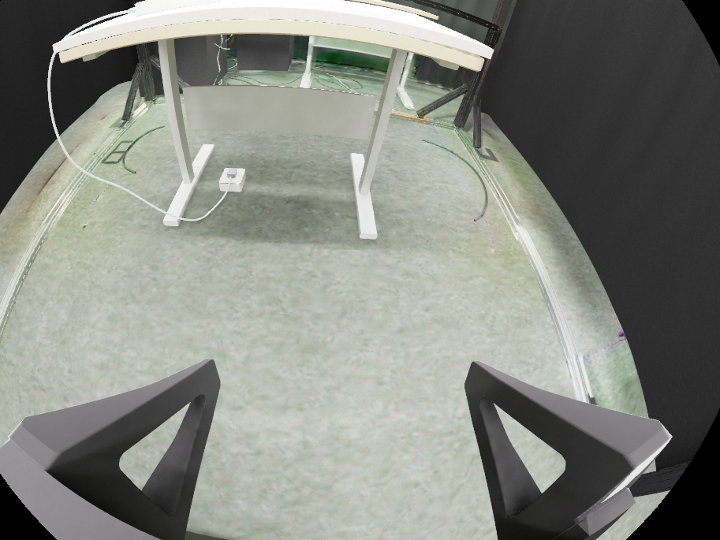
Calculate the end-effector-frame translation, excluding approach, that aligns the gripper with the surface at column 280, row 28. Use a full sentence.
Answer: Lining up the fingers on the surface at column 280, row 28 means moving them 9.1 centimetres left and 27.7 centimetres up.
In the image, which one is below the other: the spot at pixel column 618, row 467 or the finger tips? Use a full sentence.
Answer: In the image, the spot at pixel column 618, row 467 is below the finger tips.
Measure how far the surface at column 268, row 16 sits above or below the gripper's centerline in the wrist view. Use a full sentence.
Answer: According to the wrist camera, the surface at column 268, row 16 sits relative to the claw's center line at 29.6 centimetres up.
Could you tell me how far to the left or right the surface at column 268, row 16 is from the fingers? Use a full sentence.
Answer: The side offset from the fingertips to the surface at column 268, row 16 works out to 10.6 centimetres left.
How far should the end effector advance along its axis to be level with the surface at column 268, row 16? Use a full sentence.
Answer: The gripper's remaining advance to be level with the surface at column 268, row 16 is 31.3 centimetres.
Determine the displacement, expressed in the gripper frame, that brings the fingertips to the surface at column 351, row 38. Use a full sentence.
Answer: In gripper coordinates, the offset from the fingertips to the surface at column 351, row 38 is 1.3 centimetres right, 26.2 centimetres up and 34.0 centimetres forward.
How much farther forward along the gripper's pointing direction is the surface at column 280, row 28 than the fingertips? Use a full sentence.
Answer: The forward offset of the surface at column 280, row 28 from the gripper's fingertips along the gripper's pointing direction is 32.5 centimetres.
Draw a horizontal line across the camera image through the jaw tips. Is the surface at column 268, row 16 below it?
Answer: No.
